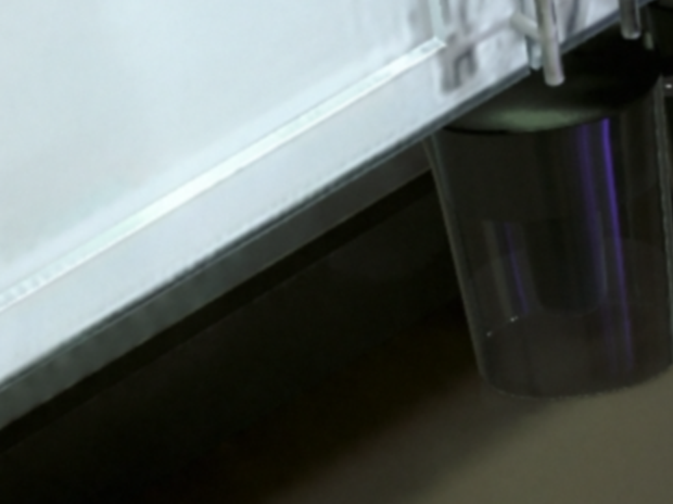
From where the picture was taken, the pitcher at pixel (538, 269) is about 3.05 meters away.
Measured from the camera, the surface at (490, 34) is 2.66 meters away.
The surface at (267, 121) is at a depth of 2.59 meters.
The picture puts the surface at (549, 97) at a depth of 2.98 meters.
